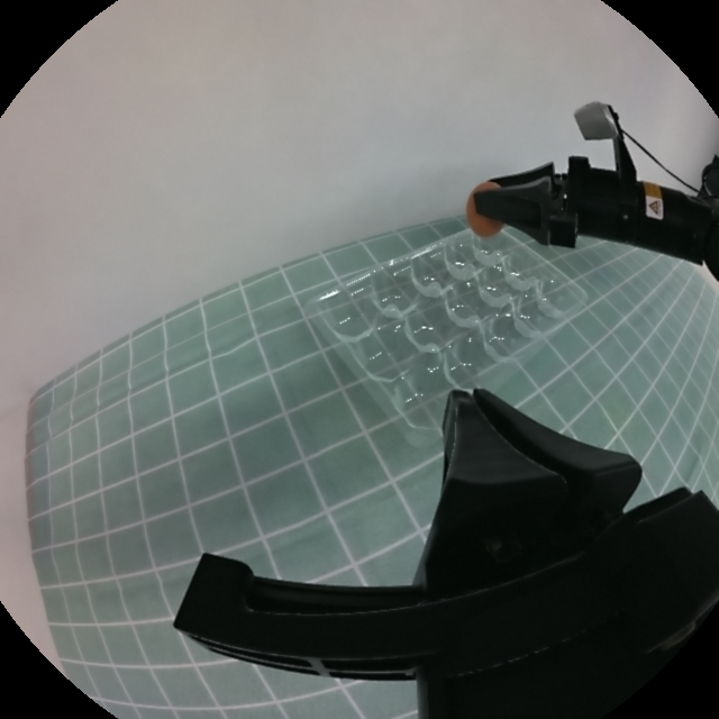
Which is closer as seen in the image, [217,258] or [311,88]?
[311,88]

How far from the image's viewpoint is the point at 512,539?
43 mm

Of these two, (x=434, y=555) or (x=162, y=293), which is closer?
(x=434, y=555)

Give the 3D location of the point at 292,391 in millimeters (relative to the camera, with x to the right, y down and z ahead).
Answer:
(-51, 25, 224)

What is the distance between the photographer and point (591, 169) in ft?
0.48

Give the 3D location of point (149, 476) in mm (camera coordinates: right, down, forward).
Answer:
(-167, 94, 184)

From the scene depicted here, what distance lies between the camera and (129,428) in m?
0.21

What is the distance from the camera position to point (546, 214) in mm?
171

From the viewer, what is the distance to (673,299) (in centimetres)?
28.0

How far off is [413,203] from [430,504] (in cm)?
31.8

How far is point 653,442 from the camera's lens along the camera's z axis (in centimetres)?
17.5

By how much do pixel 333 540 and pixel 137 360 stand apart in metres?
0.26

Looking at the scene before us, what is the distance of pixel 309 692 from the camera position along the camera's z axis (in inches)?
3.96

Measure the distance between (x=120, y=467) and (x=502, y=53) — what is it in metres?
0.57

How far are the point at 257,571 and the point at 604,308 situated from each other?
42.2cm

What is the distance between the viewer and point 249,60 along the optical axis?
0.13 metres

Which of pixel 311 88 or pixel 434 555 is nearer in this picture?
pixel 434 555
